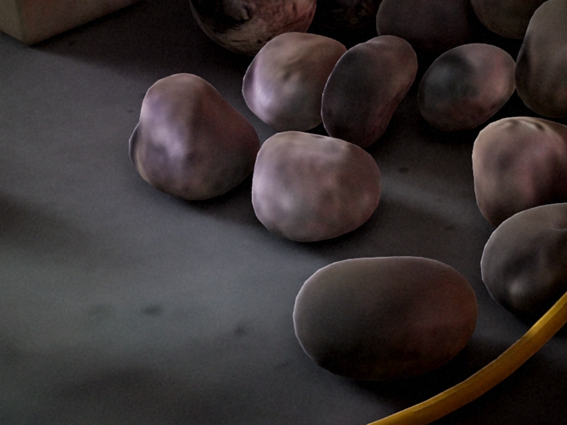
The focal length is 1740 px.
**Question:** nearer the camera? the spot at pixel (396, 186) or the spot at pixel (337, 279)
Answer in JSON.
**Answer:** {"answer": "spot at pixel (337, 279)"}

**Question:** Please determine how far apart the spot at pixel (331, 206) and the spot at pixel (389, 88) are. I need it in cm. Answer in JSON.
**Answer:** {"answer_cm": 6.1}

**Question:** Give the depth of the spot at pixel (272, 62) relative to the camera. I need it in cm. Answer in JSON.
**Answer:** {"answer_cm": 58.9}

